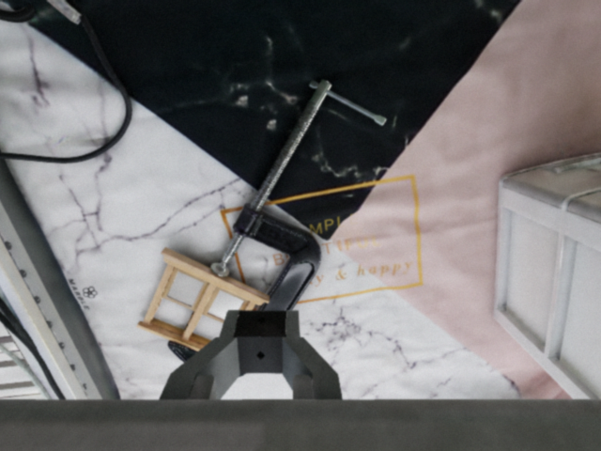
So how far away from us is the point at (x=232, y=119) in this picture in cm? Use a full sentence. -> Looking through the camera, the point at (x=232, y=119) is about 35.7 centimetres away.
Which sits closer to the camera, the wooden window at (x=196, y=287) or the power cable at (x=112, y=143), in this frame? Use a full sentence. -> Depth-wise, of the wooden window at (x=196, y=287) and the power cable at (x=112, y=143), the nearer is the power cable.
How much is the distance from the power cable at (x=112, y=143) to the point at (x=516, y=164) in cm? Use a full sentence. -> In the real scene, the power cable at (x=112, y=143) and the point at (x=516, y=164) are separated by 50.6 centimetres, point to point.
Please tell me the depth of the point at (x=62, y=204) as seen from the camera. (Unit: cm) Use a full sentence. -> The camera sees the point at (x=62, y=204) at a depth of 38.0 centimetres.
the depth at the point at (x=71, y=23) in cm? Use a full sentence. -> Along the camera's viewing axis, the point at (x=71, y=23) is 31.1 centimetres out.
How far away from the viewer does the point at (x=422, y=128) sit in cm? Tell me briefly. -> The depth at the point at (x=422, y=128) is 37.0 centimetres.
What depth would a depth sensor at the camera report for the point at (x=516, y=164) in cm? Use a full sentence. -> The estimated depth of the point at (x=516, y=164) from the camera is 39.3 centimetres.
